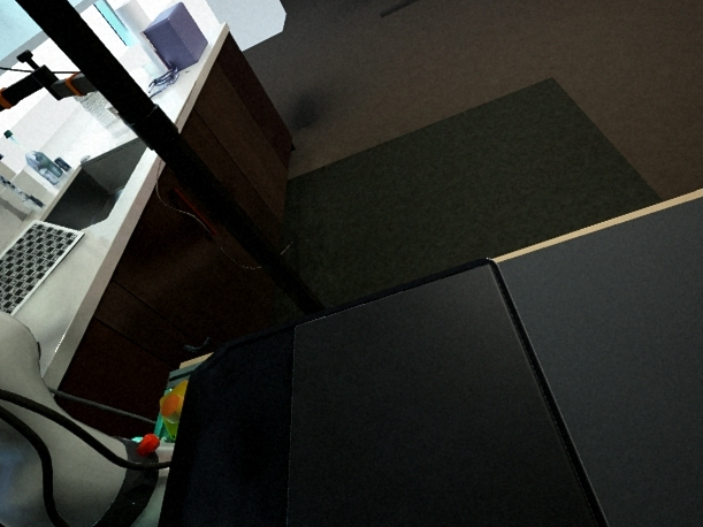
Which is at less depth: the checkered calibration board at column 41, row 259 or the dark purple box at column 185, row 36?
the checkered calibration board
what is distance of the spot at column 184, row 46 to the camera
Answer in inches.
about 75.1 inches
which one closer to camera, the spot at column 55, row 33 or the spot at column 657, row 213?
the spot at column 55, row 33
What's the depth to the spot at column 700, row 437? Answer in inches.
about 17.3 inches
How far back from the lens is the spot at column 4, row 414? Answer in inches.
about 14.6 inches
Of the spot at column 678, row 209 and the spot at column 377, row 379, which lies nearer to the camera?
the spot at column 377, row 379
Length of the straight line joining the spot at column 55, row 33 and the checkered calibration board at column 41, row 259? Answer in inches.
about 39.1 inches
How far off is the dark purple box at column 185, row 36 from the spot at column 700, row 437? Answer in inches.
about 88.7 inches
